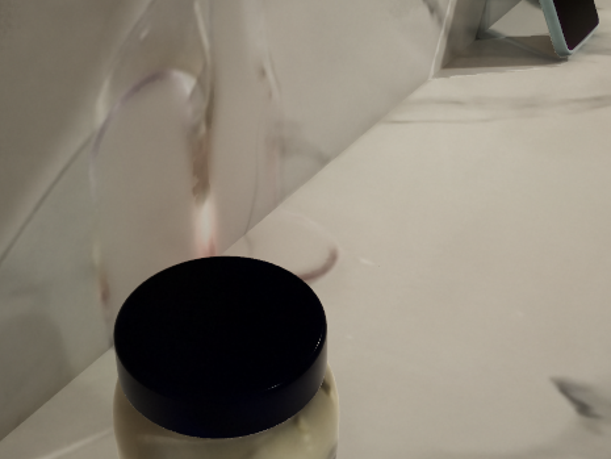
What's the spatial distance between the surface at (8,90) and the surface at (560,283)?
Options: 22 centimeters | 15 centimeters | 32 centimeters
32 centimeters
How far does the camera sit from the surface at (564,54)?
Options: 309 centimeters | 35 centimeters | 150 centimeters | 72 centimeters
72 centimeters
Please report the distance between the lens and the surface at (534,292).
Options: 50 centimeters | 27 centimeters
50 centimeters
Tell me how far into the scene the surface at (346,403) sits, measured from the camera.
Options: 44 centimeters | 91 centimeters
44 centimeters
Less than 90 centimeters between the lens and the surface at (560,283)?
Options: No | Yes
Yes
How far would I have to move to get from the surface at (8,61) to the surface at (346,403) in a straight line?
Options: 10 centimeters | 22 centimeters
22 centimeters
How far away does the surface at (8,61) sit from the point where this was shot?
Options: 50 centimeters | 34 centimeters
34 centimeters
